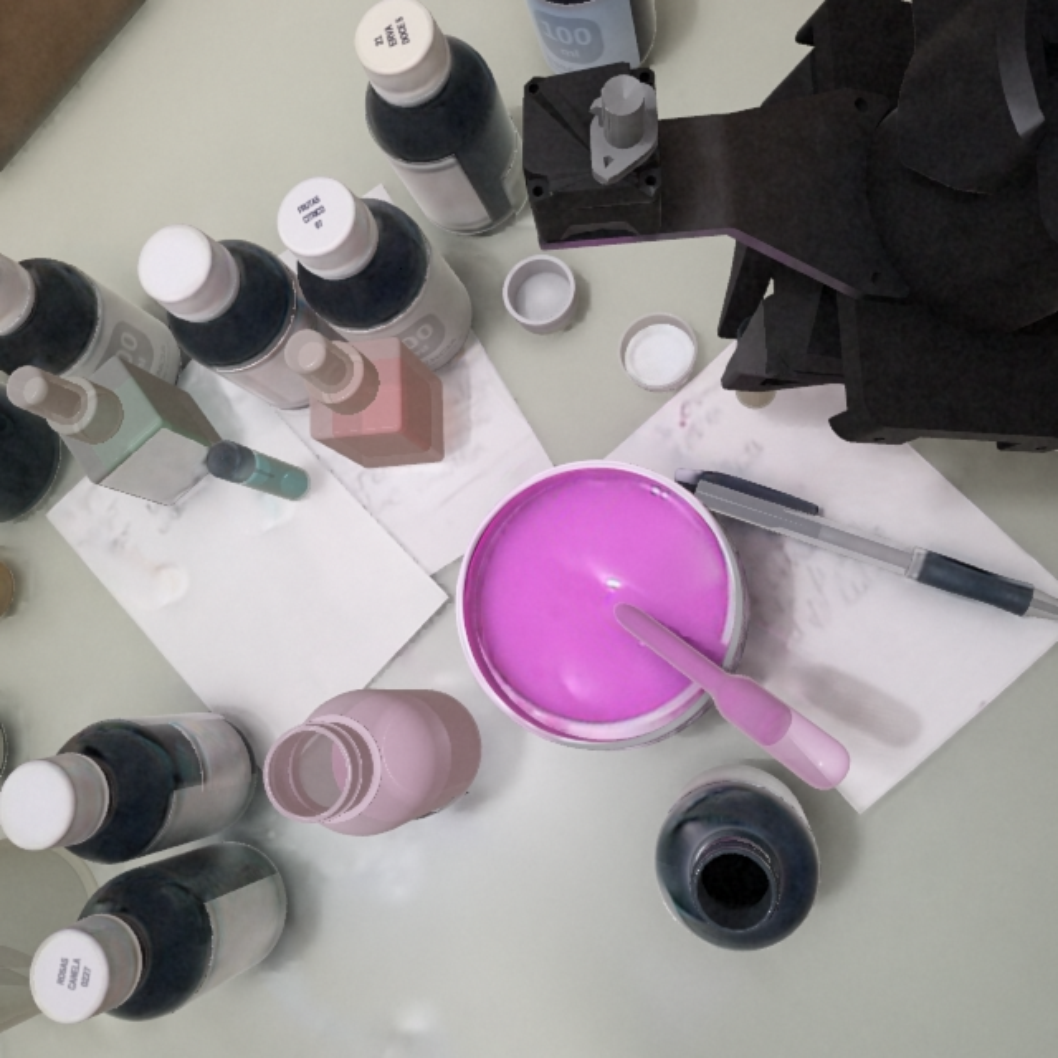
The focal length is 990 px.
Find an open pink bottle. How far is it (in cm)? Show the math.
Position in the image: (386, 771)
Edges: (371, 689), (371, 834)
Apparent size = 834 − 689 = 145 px
Actual size ≈ 4.4 cm
Depth = focal length × actual size / apparent size = 990 × 4.4 / 145 = 30.0 cm
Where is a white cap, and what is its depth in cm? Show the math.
Position in the image: (663, 356)
Edges: (617, 352), (697, 352)
Apparent size = 697 − 617 = 80 px
Actual size ≈ 3.2 cm
Depth = focal length × actual size / apparent size = 990 × 3.2 / 80 = 39.6 cm
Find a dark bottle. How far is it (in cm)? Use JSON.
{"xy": [729, 883], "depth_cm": 35.1}
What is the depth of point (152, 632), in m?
0.42
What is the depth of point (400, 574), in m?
0.39
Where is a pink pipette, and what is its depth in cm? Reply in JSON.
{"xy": [746, 705], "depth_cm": 27.7}
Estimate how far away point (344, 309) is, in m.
0.34
